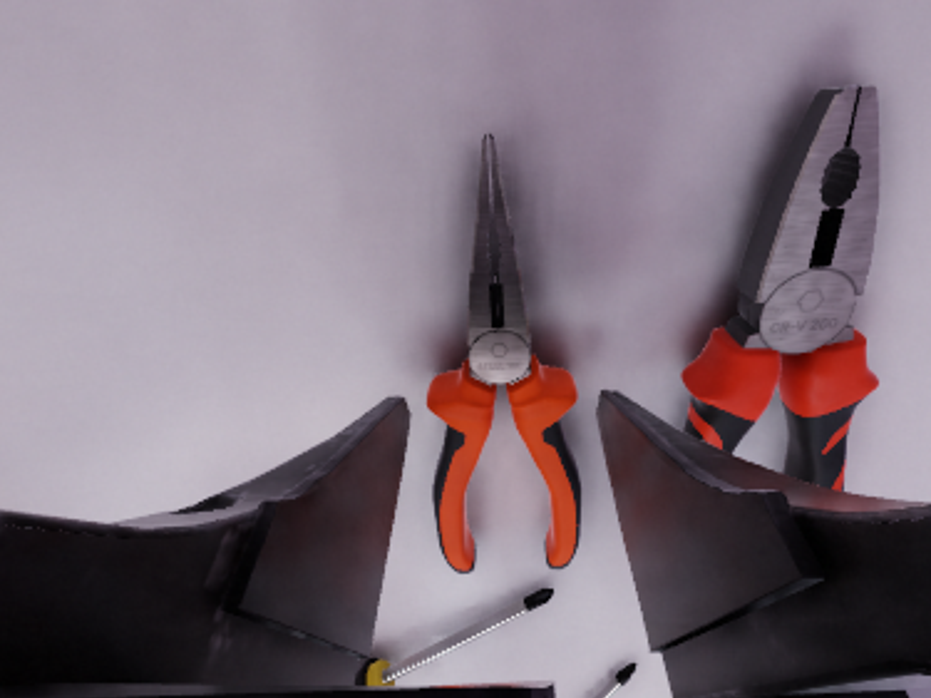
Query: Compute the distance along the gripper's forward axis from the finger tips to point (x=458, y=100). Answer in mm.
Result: Approximately 43 mm.
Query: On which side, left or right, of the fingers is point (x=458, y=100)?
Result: Left for point (x=458, y=100).
